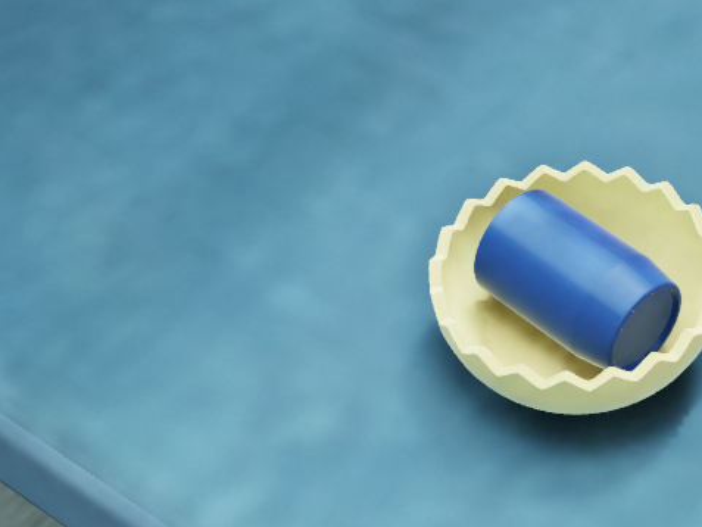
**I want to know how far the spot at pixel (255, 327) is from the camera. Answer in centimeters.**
32.2 centimetres

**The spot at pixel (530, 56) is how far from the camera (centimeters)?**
36.1 centimetres

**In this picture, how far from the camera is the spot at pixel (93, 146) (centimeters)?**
35.8 centimetres

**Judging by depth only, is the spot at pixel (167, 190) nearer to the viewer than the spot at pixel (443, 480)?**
no

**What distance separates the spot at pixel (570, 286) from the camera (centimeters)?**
29.0 centimetres

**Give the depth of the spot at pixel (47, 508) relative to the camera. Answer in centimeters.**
32.9 centimetres

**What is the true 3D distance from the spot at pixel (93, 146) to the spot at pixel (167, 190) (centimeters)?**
2.0 centimetres

